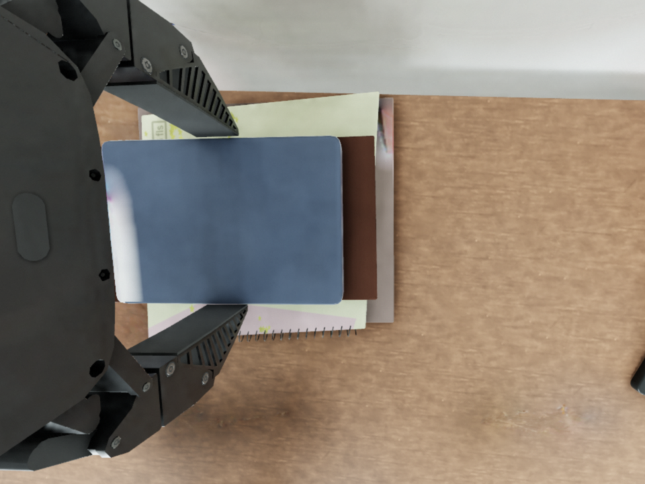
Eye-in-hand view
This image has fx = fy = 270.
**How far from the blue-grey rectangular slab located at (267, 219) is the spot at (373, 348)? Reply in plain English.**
The distance from the spot at (373, 348) to the blue-grey rectangular slab located at (267, 219) is 175 millimetres.

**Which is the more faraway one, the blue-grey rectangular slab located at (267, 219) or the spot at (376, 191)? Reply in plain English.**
From the camera's viewpoint, the farther of the blue-grey rectangular slab located at (267, 219) and the spot at (376, 191) is the spot at (376, 191).

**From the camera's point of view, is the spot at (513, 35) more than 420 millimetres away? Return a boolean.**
false

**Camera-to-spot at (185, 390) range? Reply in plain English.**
By my estimate, the spot at (185, 390) is 126 millimetres from the camera.

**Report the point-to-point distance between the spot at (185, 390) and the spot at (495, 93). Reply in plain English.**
The spot at (185, 390) and the spot at (495, 93) sit about 370 millimetres from each other.

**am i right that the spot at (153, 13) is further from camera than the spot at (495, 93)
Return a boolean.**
false

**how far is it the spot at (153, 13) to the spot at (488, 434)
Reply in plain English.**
The spot at (153, 13) and the spot at (488, 434) are 394 millimetres apart.

